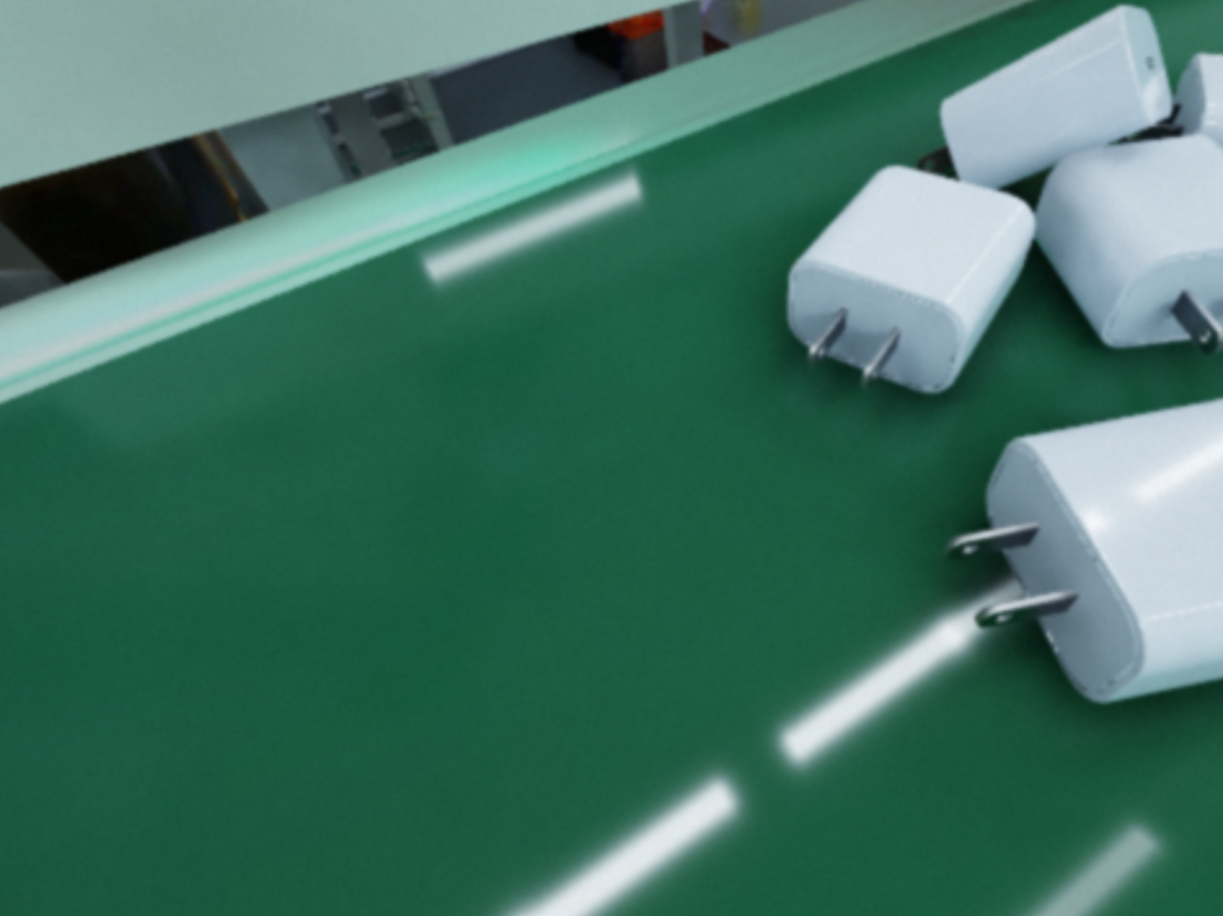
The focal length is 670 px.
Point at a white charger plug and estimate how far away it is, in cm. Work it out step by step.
Pixel: (1105, 68)
Opposite edges: (1016, 59), (1065, 157)
Size in pixels = √((1065 - 1016)² + (157 - 59)²) = 110 px
Physical size ≈ 2.6 cm
Distance = focal length × physical size / size in pixels = 670 × 2.6 / 110 = 15.8 cm
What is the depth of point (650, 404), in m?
0.159
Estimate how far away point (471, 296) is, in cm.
18.9
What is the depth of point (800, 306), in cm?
15.7
